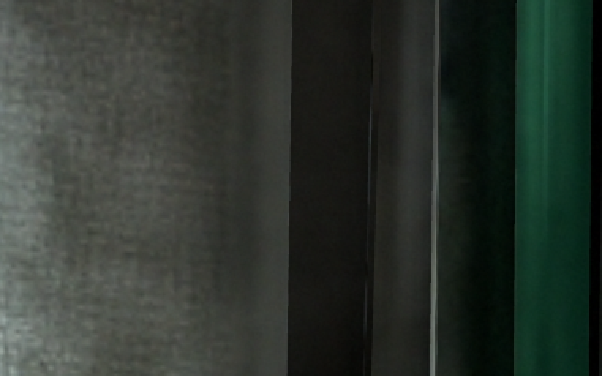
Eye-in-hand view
What's the depth to the dark brown strip at <324, 135> in millimeters? Use a full sentence.
Answer: From the viewpoint of this photo, the dark brown strip at <324, 135> is 208 mm away.
Distance from the dark brown strip at <324, 135> to the spot at <340, 54> in millimeters? Use a full sentence.
Answer: The straight-line distance between the spot at <340, 54> and the dark brown strip at <324, 135> is 12 mm.
How far does the spot at <479, 218> lie from the point of view of this shot in millimeters? Use a full sentence.
Answer: From the viewpoint of this photo, the spot at <479, 218> is 204 mm away.
What's the range from the camera to the spot at <321, 133> in millimeters? Use a full sentence.
Answer: Measured from the camera, the spot at <321, 133> is 208 mm away.
From the spot at <301, 242>, how far is the spot at <593, 54> in millimeters? Reply in plain English.
Answer: Straight-line distance, the spot at <301, 242> to the spot at <593, 54>: 52 mm.
distance the spot at <479, 218> and the spot at <291, 218>
Report lengths in millimeters. Use a full sentence.
Answer: The Euclidean distance from the spot at <479, 218> to the spot at <291, 218> measures 29 mm.
For this image, determine the depth of the spot at <293, 114>. Report lengths in millimeters. Use a full sentence.
Answer: From the lens, the spot at <293, 114> is about 207 mm away.
